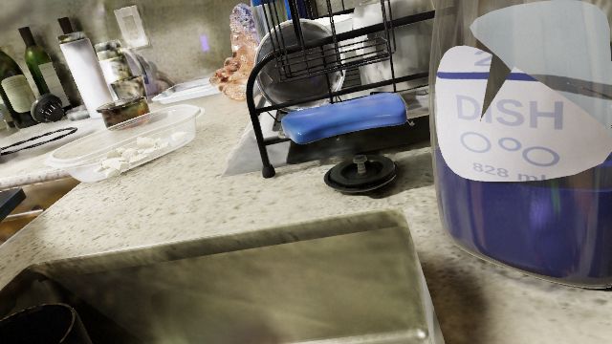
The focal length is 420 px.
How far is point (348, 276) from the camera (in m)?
0.43
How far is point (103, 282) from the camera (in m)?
0.45
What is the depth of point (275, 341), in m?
0.47
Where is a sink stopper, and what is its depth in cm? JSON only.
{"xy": [378, 172], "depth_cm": 45.0}
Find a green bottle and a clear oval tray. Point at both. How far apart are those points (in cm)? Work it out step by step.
Green bottle: at (37, 58), depth: about 124.7 cm
Clear oval tray: at (157, 130), depth: about 65.7 cm
Offset across the image: about 62.0 cm
Depth offset = 124.7 - 65.7 = 59.0 cm
Straight-line distance = sqrt(offset across the image^2 + depth offset^2) = sqrt(62.0^2 + 59.0^2) = 85.6 cm
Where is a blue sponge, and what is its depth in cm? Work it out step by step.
Location: (330, 121)
Edges: (283, 130), (405, 105)
Span in pixels = sqrt((405 - 283)^2 + (130 - 105)^2) = 125 px
Actual span: about 11.5 cm
Distance = focal length * actual span / span in pixels = 420 * 11.5 / 125 = 38.6 cm
